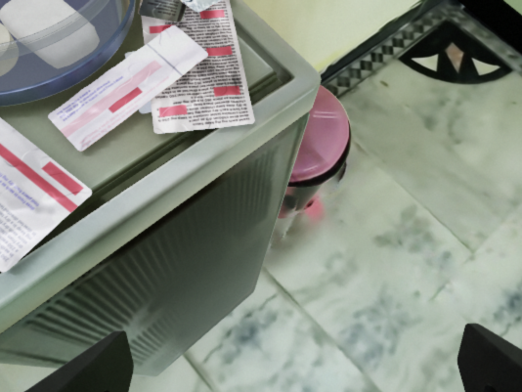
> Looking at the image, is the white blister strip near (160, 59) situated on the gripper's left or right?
To line up with the white blister strip near (160, 59), the gripper must shift left.
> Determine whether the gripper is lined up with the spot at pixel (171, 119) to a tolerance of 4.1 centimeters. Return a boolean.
False
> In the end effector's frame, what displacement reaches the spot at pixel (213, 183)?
The fingertips will meet the spot at pixel (213, 183) after a gripper-frame move of 6 centimeters left, 5 centimeters down and 22 centimeters forward.
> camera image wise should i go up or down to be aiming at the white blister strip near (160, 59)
To be aimed dead at the white blister strip near (160, 59), I should move in my camera view up.
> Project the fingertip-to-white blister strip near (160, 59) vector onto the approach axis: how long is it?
To be level with the white blister strip near (160, 59), the gripper must still advance 24 centimeters.
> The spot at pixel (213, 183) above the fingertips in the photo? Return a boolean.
True.
